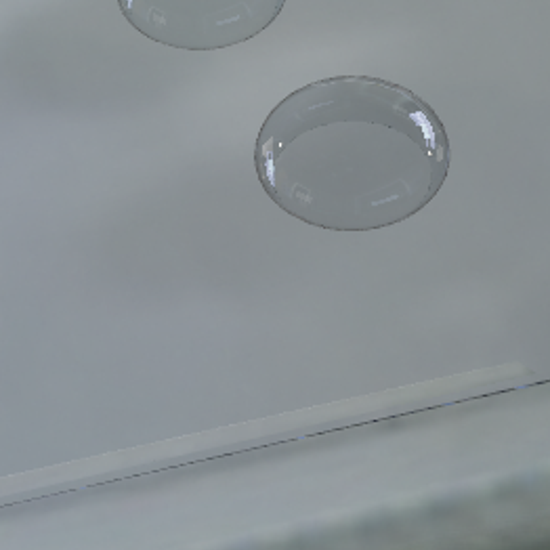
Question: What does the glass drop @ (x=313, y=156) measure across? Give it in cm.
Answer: 1.8 centimetres.

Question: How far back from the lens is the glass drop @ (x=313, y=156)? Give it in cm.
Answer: 22.7 centimetres.

